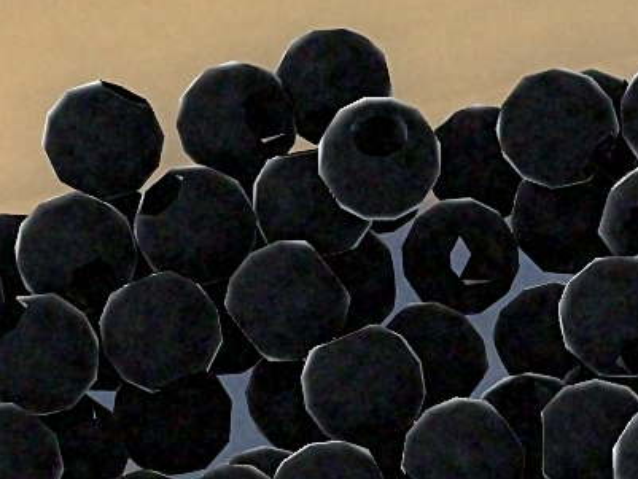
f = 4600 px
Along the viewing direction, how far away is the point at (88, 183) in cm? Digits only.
54.4
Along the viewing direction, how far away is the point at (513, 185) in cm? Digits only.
56.2
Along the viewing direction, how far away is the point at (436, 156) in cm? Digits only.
53.3
